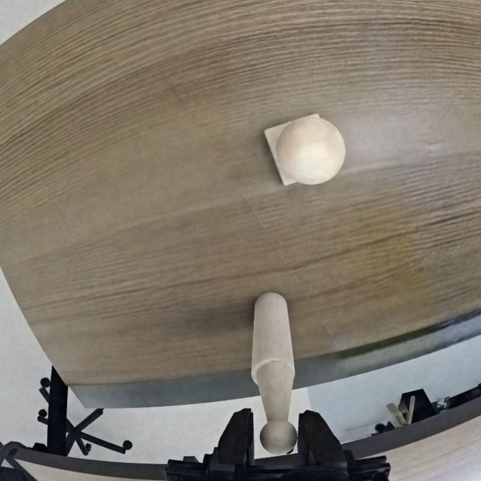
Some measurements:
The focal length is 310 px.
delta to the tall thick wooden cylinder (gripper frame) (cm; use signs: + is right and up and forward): [0.3, 3.4, 5.4]
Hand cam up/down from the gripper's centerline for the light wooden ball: up
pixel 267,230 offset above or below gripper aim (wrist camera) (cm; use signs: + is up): 10.9
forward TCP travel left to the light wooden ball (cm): 1.3
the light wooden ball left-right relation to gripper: right
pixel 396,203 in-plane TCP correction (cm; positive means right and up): [10.6, 13.3]
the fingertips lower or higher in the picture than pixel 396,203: lower
